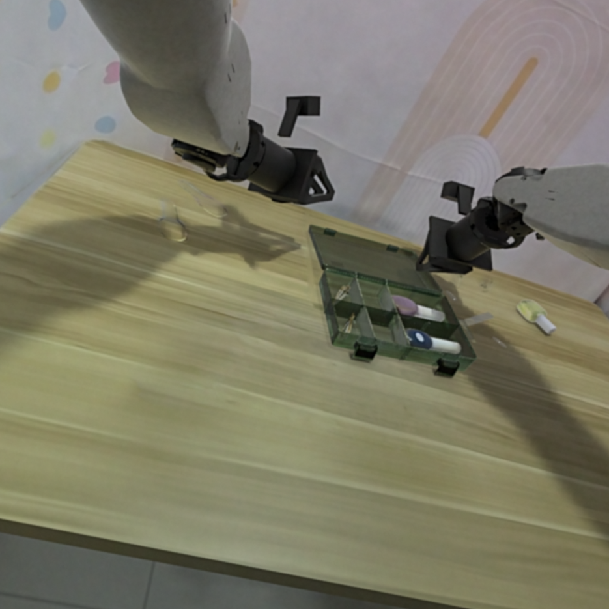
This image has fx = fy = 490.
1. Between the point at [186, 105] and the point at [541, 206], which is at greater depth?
the point at [541, 206]
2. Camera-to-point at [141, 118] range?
432 mm
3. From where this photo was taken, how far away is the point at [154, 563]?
1049 mm
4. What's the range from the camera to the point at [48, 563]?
971 mm
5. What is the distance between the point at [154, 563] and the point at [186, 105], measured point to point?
998 mm
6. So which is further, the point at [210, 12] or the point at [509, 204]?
the point at [509, 204]
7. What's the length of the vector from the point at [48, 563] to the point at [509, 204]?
1053 mm
